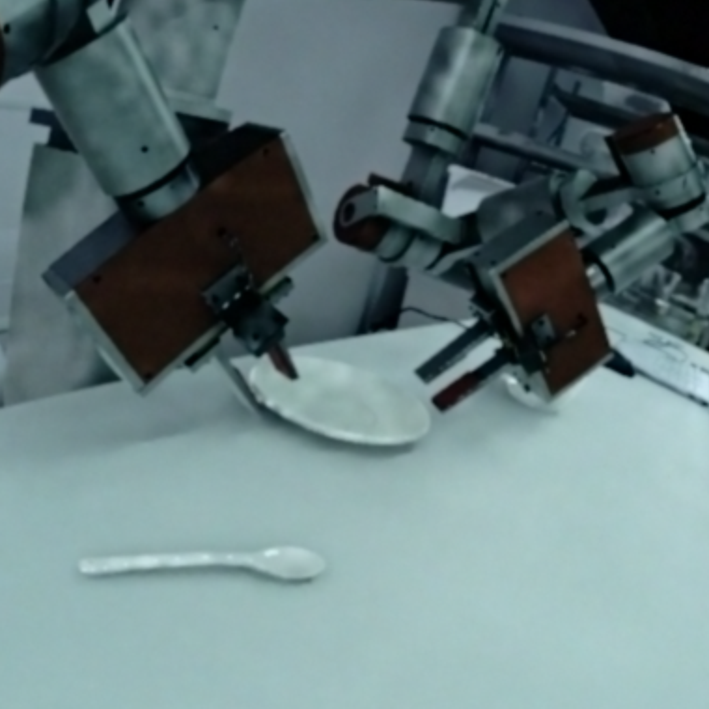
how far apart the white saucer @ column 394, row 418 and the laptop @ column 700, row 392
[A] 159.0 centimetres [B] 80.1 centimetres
[B]

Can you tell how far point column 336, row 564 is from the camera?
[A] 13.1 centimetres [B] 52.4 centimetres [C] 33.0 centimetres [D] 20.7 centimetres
[C]

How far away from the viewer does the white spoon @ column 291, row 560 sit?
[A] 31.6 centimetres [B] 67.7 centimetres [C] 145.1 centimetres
[A]

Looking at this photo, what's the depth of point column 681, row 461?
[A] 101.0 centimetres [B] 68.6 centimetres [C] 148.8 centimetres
[B]

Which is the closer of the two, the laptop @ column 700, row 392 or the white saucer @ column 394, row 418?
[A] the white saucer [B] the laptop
[A]

